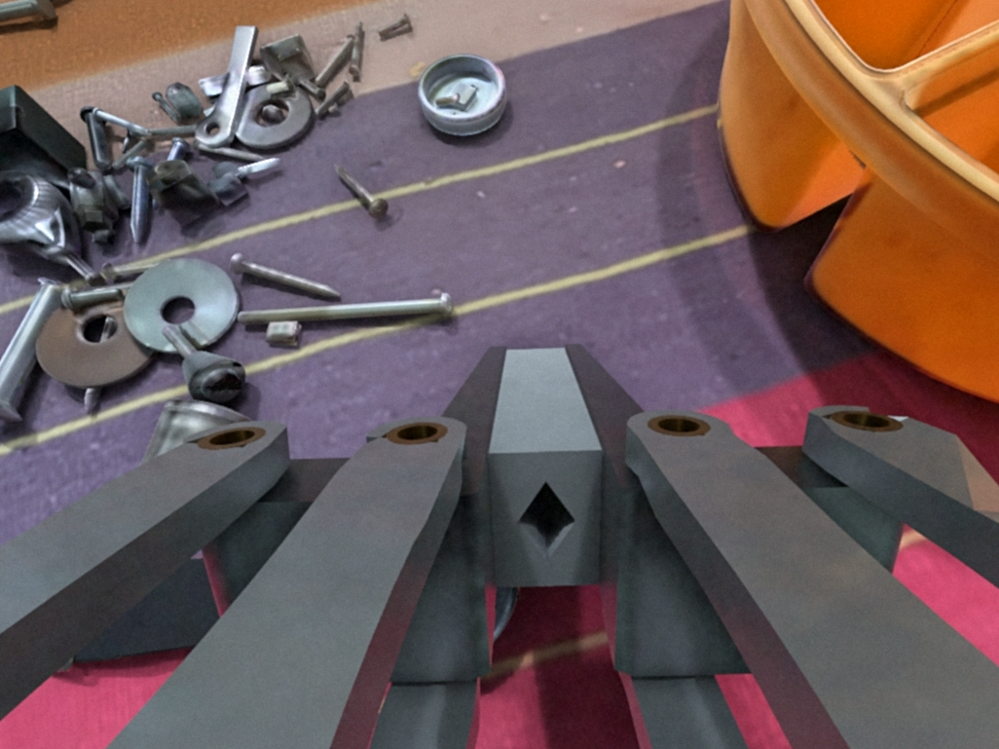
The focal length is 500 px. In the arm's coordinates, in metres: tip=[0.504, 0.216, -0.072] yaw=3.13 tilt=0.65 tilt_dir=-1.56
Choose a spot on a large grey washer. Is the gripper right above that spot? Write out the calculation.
Large grey washer: pixel (162, 280)
Where the gripper would land: (537, 403)
Offset right in the picture: about -0.101 m
Offset up in the picture: about 0.038 m
Picture right, in the arm's axes = (cos(yaw), sin(yaw)) = (cos(3.13), sin(3.13)) = (-1.000, 0.012)
Picture up, in the arm's axes = (-sin(yaw), cos(yaw)) = (-0.012, -1.000)
Move = offset right * picture right + offset up * picture up = -0.101 * (-1.000, 0.012) + 0.038 * (-0.012, -1.000) = (0.101, -0.039) m
Target = tip + move = (0.504, 0.216) + (0.101, -0.039) = (0.605, 0.177) m
Distance to move = sqrt(0.101^2 + (-0.039)^2) = 0.108 m
Lined up (within 0.02 m)? 0.108 >= 0.02, so no
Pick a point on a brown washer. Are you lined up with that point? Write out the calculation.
Brown washer: pixel (64, 365)
Where the gripper would land: (537, 403)
Offset right in the picture: about -0.120 m
Offset up in the picture: about 0.013 m
Picture right, in the arm's axes = (cos(yaw), sin(yaw)) = (cos(3.13), sin(3.13)) = (-1.000, 0.012)
Picture up, in the arm's axes = (-sin(yaw), cos(yaw)) = (-0.012, -1.000)
Move = offset right * picture right + offset up * picture up = -0.120 * (-1.000, 0.012) + 0.013 * (-0.012, -1.000) = (0.120, -0.014) m
Target = tip + move = (0.504, 0.216) + (0.120, -0.014) = (0.624, 0.202) m
Distance to move = sqrt(0.120^2 + (-0.014)^2) = 0.121 m
Lined up (within 0.02 m)? 0.121 >= 0.02, so no
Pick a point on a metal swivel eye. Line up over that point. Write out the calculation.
Metal swivel eye: pixel (20, 218)
Where the gripper would land: (537, 403)
Offset right in the picture: about -0.137 m
Offset up in the picture: about 0.053 m
Picture right, in the arm's axes = (cos(yaw), sin(yaw)) = (cos(3.13), sin(3.13)) = (-1.000, 0.012)
Picture up, in the arm's axes = (-sin(yaw), cos(yaw)) = (-0.012, -1.000)
Move = offset right * picture right + offset up * picture up = -0.137 * (-1.000, 0.012) + 0.053 * (-0.012, -1.000) = (0.136, -0.055) m
Target = tip + move = (0.504, 0.216) + (0.136, -0.055) = (0.640, 0.161) m
Distance to move = sqrt(0.136^2 + (-0.055)^2) = 0.147 m
Lined up to begin with (within 0.02 m)? 0.147 >= 0.02, so no
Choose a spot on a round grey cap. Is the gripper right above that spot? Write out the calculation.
Round grey cap: pixel (479, 102)
Where the gripper would land: (537, 403)
Offset right in the picture: about -0.014 m
Offset up in the picture: about 0.100 m
Picture right, in the arm's axes = (cos(yaw), sin(yaw)) = (cos(3.13), sin(3.13)) = (-1.000, 0.012)
Picture up, in the arm's axes = (-sin(yaw), cos(yaw)) = (-0.012, -1.000)
Move = offset right * picture right + offset up * picture up = -0.014 * (-1.000, 0.012) + 0.100 * (-0.012, -1.000) = (0.013, -0.100) m
Target = tip + move = (0.504, 0.216) + (0.013, -0.100) = (0.517, 0.116) m
Distance to move = sqrt(0.013^2 + (-0.100)^2) = 0.101 m
Lined up (within 0.02 m)? 0.101 >= 0.02, so no
